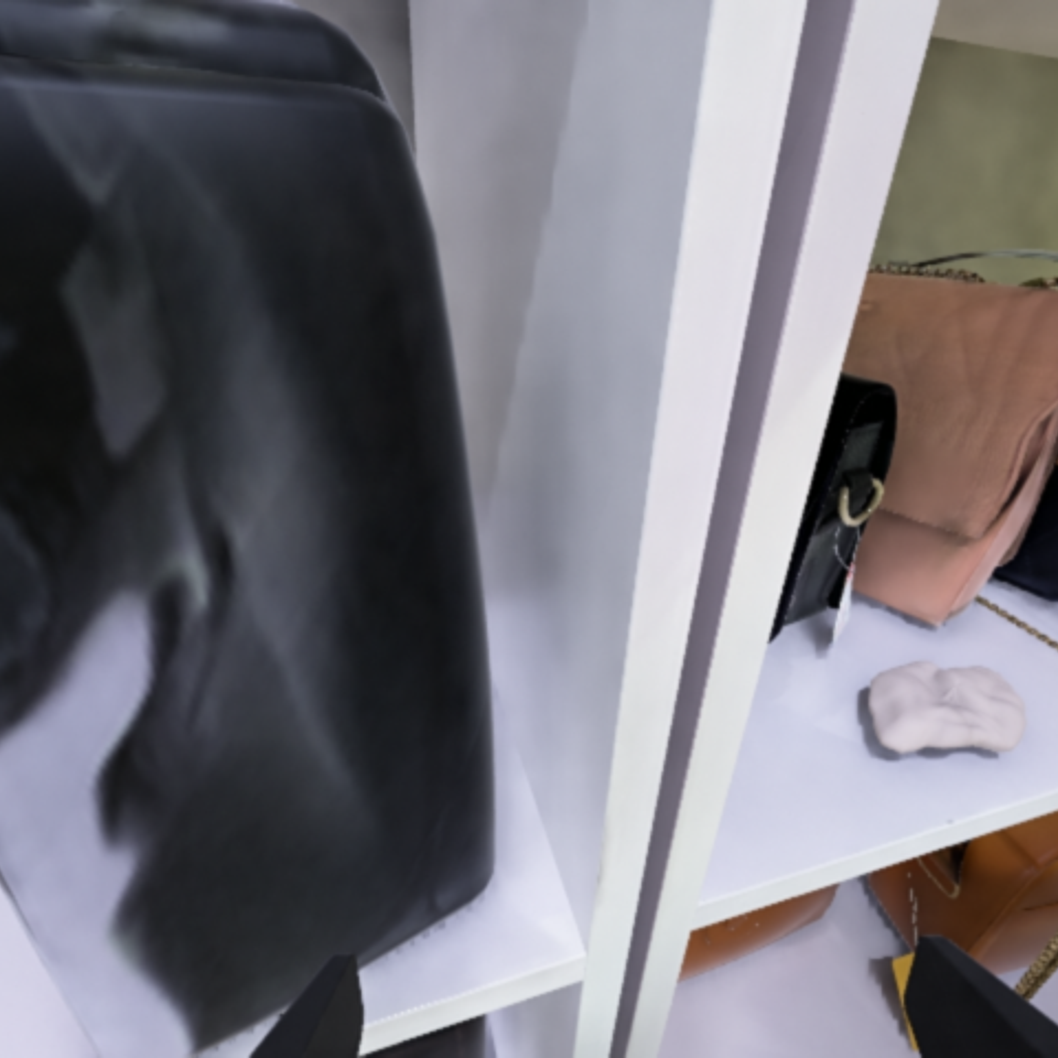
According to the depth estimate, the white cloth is 26.8 cm from the camera.
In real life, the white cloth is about 6.7 cm long.
